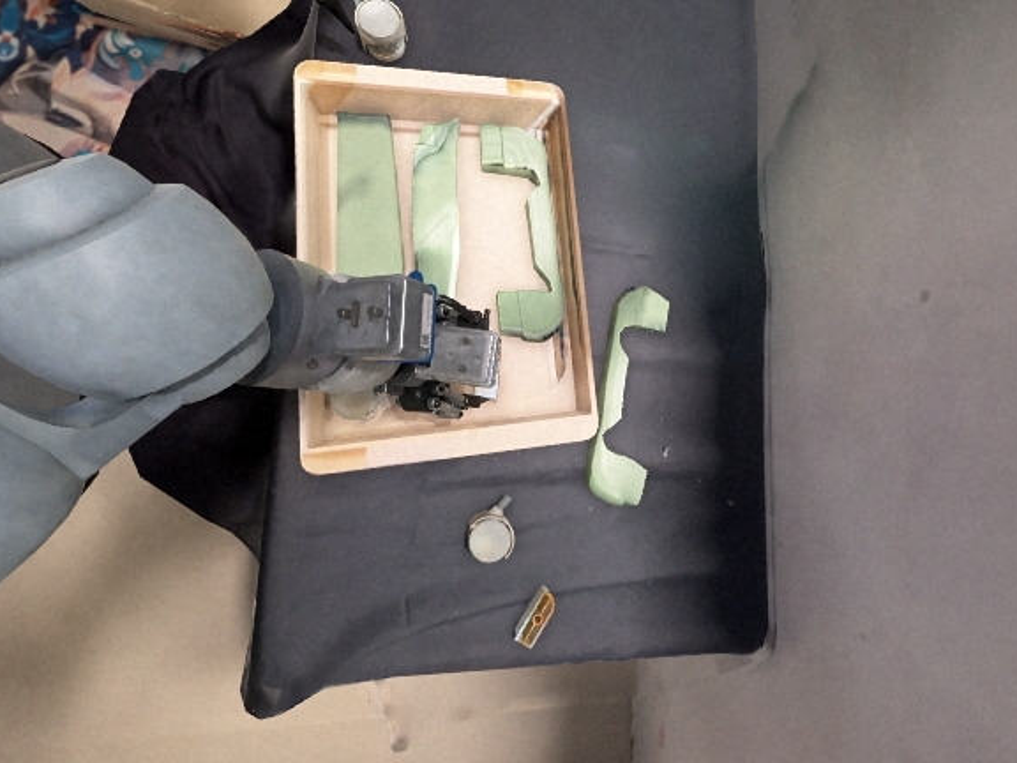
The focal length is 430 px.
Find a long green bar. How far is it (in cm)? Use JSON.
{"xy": [382, 232], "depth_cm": 46.4}
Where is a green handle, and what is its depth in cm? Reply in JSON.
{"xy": [622, 474], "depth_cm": 49.9}
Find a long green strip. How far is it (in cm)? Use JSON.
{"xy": [435, 140], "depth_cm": 48.7}
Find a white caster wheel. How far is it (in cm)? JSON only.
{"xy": [389, 25], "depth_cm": 47.0}
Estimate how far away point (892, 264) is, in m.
0.414
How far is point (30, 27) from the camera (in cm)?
77.0
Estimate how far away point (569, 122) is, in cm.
54.1
